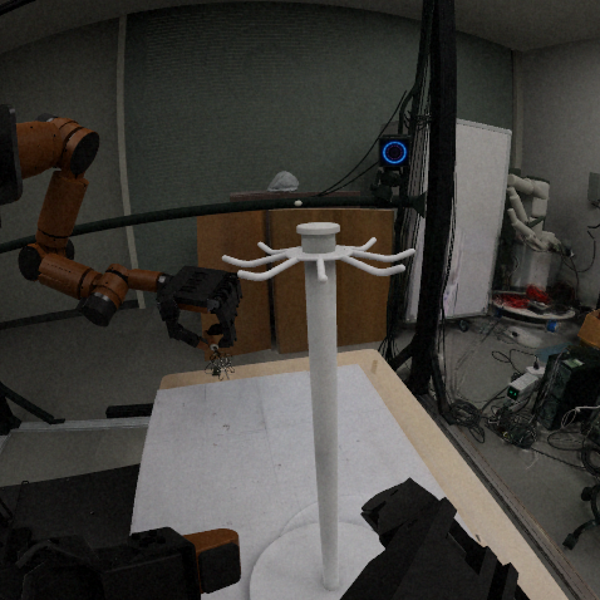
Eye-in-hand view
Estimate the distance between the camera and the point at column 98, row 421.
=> approx. 1.59 m
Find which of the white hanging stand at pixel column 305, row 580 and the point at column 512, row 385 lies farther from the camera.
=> the point at column 512, row 385
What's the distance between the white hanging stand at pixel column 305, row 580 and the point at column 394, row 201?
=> approx. 1.31 m
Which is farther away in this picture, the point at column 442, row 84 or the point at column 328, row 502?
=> the point at column 442, row 84
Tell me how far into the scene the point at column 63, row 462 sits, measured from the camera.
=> approx. 1.32 m
